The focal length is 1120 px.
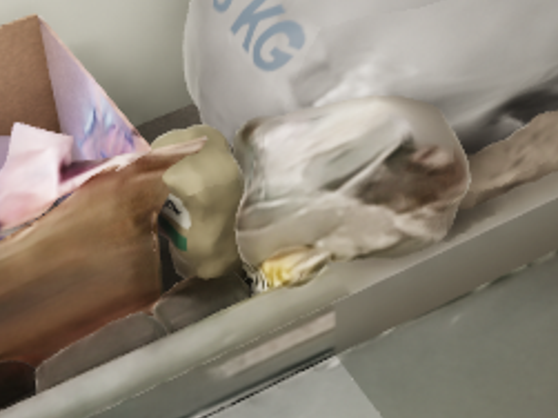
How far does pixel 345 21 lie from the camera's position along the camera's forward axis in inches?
41.40

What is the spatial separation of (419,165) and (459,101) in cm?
12.3

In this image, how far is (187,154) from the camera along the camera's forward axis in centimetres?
103.0

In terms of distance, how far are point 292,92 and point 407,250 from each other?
18.6 cm

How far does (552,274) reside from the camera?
1174 mm

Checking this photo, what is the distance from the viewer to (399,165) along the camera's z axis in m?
1.032

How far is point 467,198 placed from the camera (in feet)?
3.685

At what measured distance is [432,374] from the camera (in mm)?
1092

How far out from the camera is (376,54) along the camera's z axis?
1061 mm

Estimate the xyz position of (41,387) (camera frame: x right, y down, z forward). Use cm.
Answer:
(-21.8, 16.4, 101.7)

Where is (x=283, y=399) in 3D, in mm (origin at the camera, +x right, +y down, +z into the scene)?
(4, 183, 1078)

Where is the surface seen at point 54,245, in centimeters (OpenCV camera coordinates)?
(-19.4, 3.2, 96.0)

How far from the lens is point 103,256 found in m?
1.016

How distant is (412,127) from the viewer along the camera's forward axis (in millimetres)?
1049

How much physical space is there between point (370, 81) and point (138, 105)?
1.233ft
